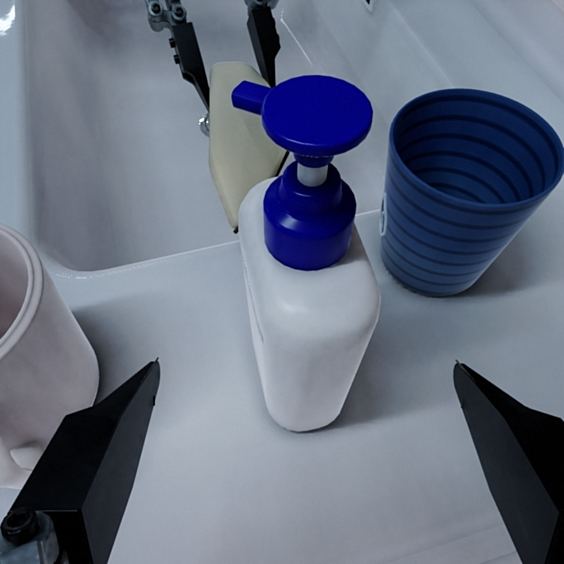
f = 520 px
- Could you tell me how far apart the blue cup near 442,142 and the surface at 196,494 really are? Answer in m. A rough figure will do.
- About 0.23 m
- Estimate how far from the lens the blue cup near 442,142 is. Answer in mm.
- About 293 mm
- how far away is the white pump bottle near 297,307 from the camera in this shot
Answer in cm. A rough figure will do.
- About 17 cm
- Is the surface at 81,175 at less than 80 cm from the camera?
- Yes
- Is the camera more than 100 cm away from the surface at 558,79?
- No
